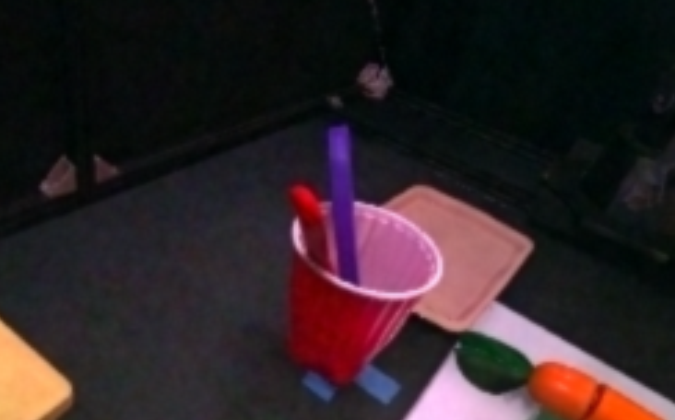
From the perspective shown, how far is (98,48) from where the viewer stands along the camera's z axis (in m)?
0.412

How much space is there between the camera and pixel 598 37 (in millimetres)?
775

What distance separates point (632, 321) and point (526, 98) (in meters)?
0.425

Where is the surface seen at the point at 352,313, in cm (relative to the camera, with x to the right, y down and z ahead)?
(0.4, 6.5, 30.6)

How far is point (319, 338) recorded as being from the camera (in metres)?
0.328

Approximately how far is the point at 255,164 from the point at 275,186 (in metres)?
0.051

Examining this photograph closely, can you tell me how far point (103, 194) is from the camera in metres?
0.462

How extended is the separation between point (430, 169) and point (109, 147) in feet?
1.416

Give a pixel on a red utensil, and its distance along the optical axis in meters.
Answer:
(308, 208), 0.235 meters

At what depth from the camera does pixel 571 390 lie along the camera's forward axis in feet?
1.220

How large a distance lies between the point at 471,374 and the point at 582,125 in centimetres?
58.4

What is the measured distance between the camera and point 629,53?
777mm

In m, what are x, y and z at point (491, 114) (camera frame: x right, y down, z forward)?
(0.237, -0.155, 0.894)

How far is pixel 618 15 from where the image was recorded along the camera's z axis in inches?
29.84

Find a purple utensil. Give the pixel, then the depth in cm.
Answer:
(341, 178), 33.8 cm

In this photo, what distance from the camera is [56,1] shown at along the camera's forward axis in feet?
1.155

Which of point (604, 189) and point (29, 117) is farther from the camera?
point (604, 189)
